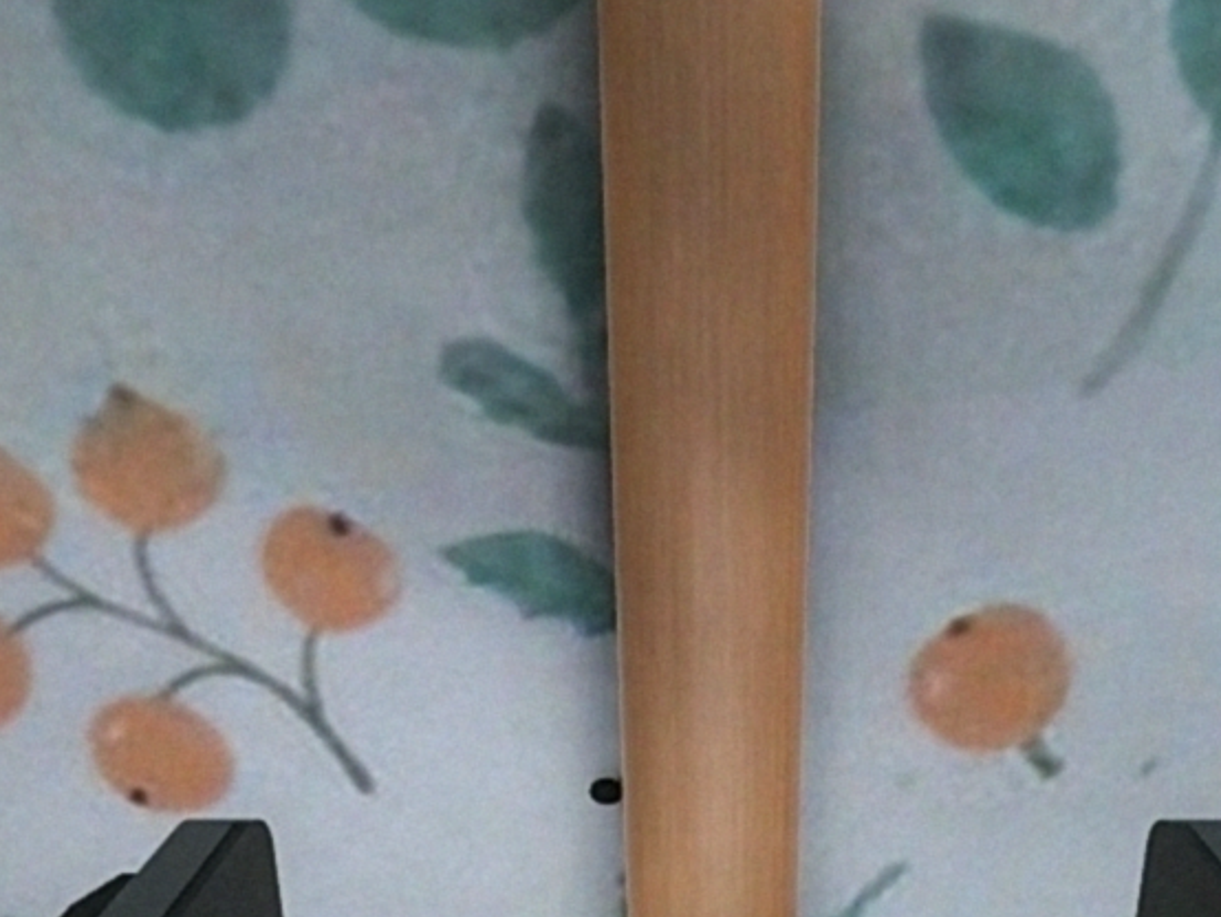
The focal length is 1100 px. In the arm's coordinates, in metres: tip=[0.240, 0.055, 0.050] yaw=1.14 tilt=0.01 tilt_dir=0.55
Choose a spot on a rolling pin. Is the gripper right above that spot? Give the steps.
Rolling pin: pixel (728, 71)
Going straight down, the gripper lands at: (703, 735)
Error right in the picture ≈ 0.003 m
Error up in the picture ≈ 0.080 m
Picture right, in the arm's axes = (cos(yaw), sin(yaw)) = (cos(1.14), sin(1.14)) = (0.418, 0.909)
Picture up, in the arm's axes = (-sin(yaw), cos(yaw)) = (-0.909, 0.418)
Move = error right × picture right + error up × picture up = 0.003 × (0.418, 0.909) + 0.080 × (-0.909, 0.418) = (-0.071, 0.036) m
Goal = tip + move = (0.240, 0.055) + (-0.071, 0.036) = (0.169, 0.091) m
Distance to move = √((-0.071)² + 0.036²) = 0.080 m
Lined up (within 0.02 m)? 0.080 ≥ 0.02, so no
